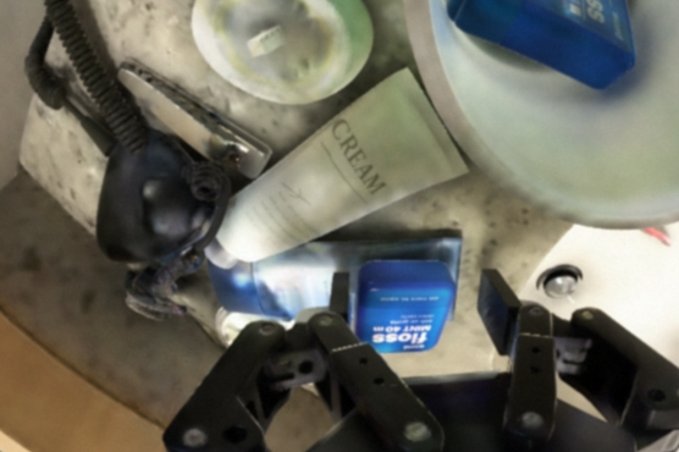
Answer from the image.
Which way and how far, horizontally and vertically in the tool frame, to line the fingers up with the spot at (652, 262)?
right by 27.0 centimetres / down by 6.3 centimetres
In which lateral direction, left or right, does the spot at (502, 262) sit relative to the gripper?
right
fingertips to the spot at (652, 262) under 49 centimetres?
yes
